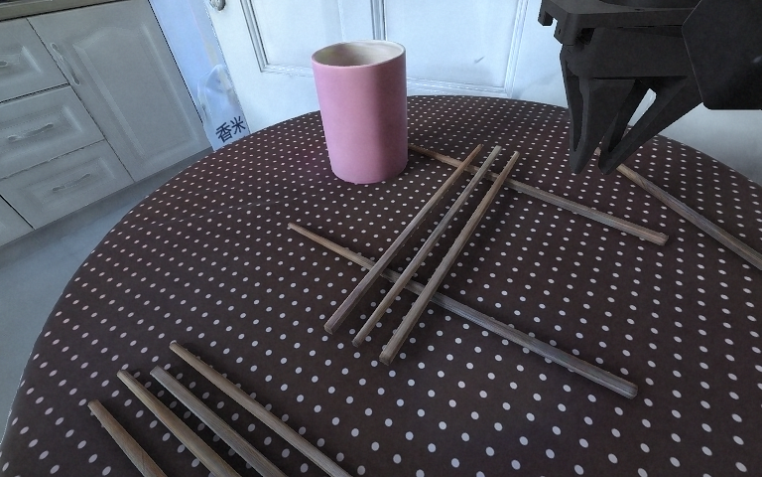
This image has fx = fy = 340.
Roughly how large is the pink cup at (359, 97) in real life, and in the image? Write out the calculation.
Real size: about 13.6 cm
Opposite edges: (357, 39), (363, 183)
Size in the image = sqrt((363 - 357)^2 + (183 - 39)^2) = 144 px
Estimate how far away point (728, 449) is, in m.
0.157
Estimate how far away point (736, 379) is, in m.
0.180
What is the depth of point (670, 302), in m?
0.216
